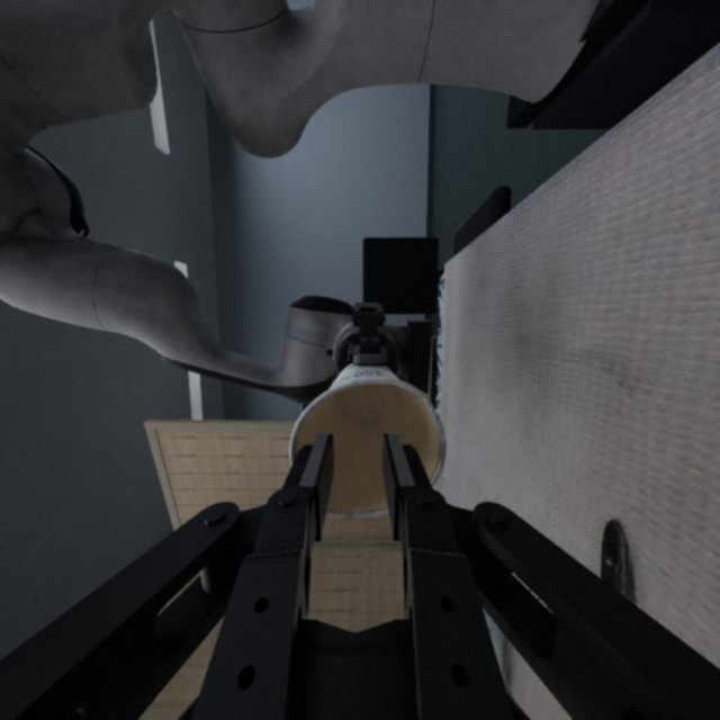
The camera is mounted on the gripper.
### Along the approach direction, how far is pixel (711,19) past the fingertips in mm?
159 mm

### which way to nudge the arm for pixel (258,51), left or right
Left

### Guess how far pixel (521,488) is from the lens. Use mm.
357 mm

### How far sideways must you move the gripper to be aligned with pixel (521,488) in mm?
Right: 228 mm

### Exercise: find the lateral displacement from the fingertips to pixel (711,19). Use mm.
Right: 282 mm

### Ignoring left-right and up-down, how far ahead of the fingers along the tool axis is pixel (258,51) in mm?
211 mm

### In camera terms, does the TCP go up or down to point at pixel (258,51)?
Up

